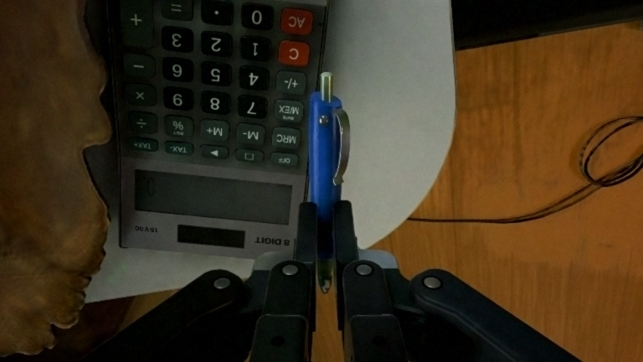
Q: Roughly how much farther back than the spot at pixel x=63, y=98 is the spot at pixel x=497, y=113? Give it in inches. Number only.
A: 32.3
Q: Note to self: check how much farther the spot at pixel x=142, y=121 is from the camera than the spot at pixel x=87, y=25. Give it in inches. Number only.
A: 2.0
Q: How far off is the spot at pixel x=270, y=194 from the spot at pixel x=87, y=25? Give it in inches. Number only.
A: 4.6
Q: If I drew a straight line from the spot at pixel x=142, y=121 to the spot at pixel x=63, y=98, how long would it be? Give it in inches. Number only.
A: 1.4
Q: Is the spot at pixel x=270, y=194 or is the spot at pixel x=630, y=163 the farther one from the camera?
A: spot at pixel x=630, y=163
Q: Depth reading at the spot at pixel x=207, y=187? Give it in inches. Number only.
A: 10.3
